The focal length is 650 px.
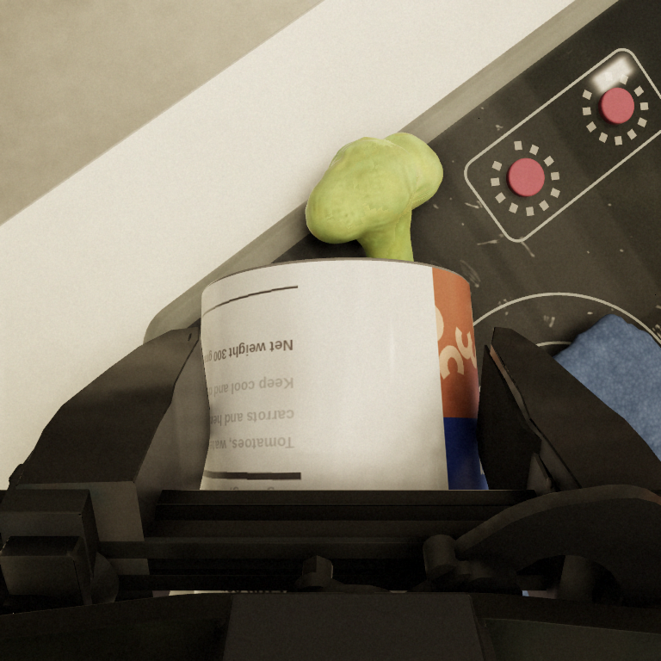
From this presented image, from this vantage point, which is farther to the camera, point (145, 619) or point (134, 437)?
point (134, 437)

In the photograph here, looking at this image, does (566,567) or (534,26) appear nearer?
(566,567)

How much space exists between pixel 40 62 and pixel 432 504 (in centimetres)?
89.3

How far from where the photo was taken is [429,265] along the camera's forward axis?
0.427 ft

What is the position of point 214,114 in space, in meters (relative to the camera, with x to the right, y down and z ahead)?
(-0.033, -0.061, 0.184)

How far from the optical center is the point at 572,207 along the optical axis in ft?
0.646

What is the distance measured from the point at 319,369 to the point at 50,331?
9.5 cm

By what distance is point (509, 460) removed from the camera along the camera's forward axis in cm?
10.2

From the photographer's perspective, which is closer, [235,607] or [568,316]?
[235,607]

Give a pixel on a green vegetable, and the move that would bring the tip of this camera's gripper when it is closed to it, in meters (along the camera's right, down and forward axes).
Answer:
(365,206), offset (0.006, -0.041, 0.029)

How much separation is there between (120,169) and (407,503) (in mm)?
132

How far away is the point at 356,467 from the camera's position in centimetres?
11.6

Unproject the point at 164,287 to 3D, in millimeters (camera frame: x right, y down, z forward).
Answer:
(-46, -12, 183)

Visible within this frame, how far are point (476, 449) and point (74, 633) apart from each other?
8.6 centimetres

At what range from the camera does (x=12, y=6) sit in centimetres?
81.0

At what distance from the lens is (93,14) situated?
2.706 ft

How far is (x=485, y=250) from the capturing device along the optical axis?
19.3 cm

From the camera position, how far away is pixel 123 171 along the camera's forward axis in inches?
7.10
